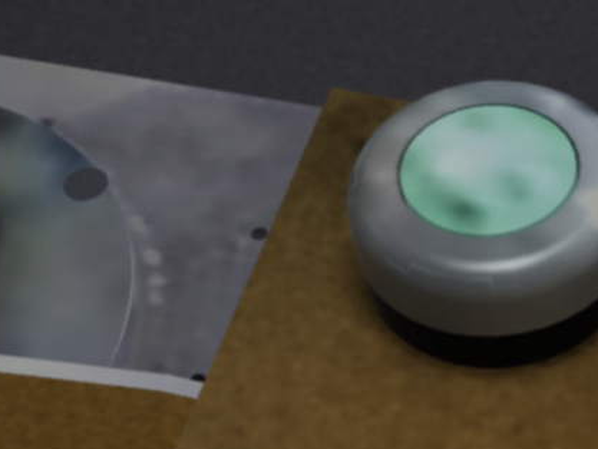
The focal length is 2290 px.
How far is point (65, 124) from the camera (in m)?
1.25
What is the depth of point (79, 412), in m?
0.85
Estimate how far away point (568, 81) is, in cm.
237.4
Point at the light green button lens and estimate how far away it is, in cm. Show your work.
Location: (504, 149)
Opposite edges: (400, 172), (576, 172)
Span in the image = 576 - 400 = 176 px
Real span ≈ 4.4 cm
Depth = focal length × real span / span in the image = 2290 × 4.4 / 176 = 57.2 cm
